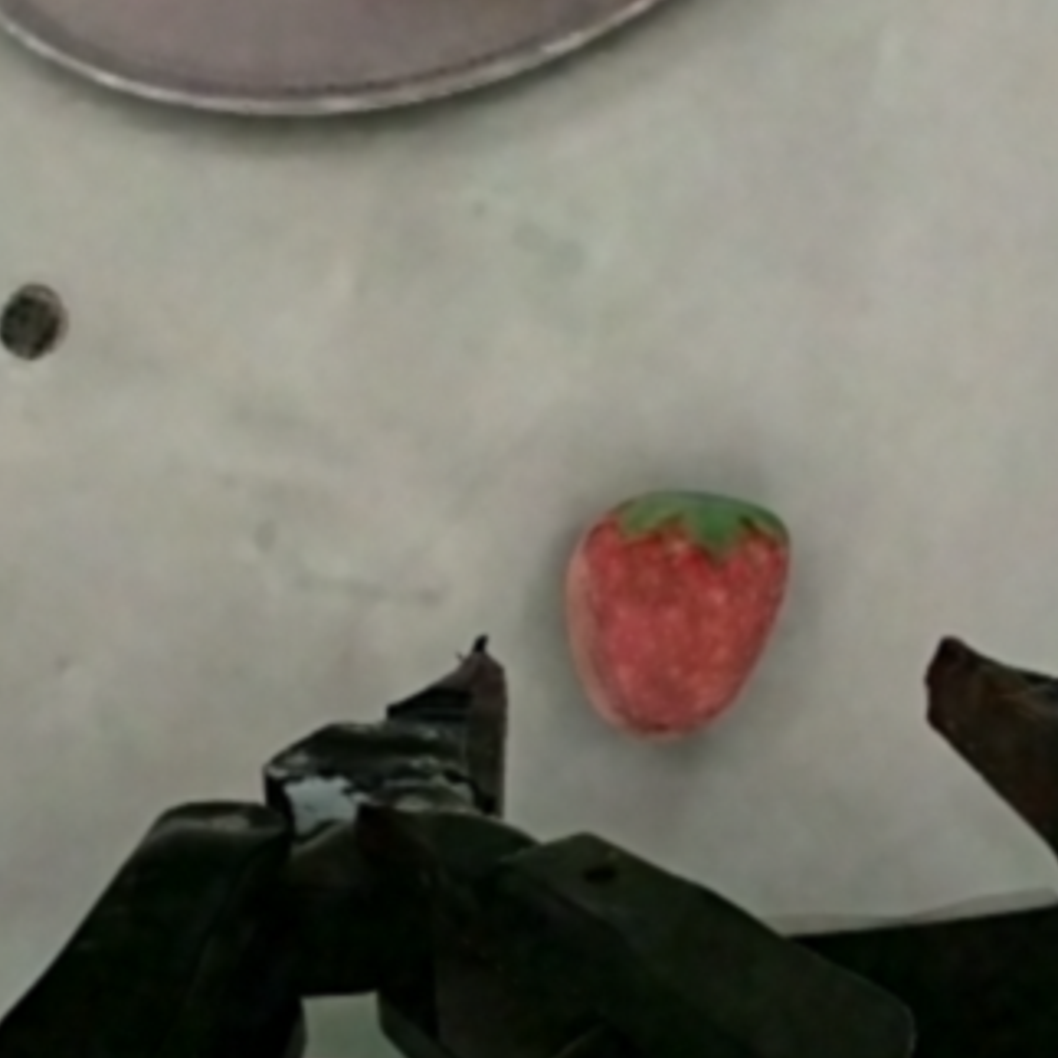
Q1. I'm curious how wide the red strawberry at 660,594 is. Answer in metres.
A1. 0.048 metres.

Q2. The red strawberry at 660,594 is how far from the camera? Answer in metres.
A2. 0.212 metres.

